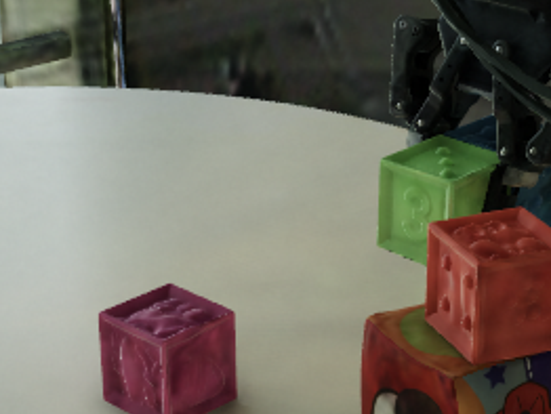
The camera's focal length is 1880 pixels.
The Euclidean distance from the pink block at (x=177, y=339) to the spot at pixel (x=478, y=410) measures 174 millimeters.
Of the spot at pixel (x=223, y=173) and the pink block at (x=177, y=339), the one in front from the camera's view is the pink block at (x=177, y=339).
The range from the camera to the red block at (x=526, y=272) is 910 millimeters.
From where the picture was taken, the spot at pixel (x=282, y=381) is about 1072 millimeters away.
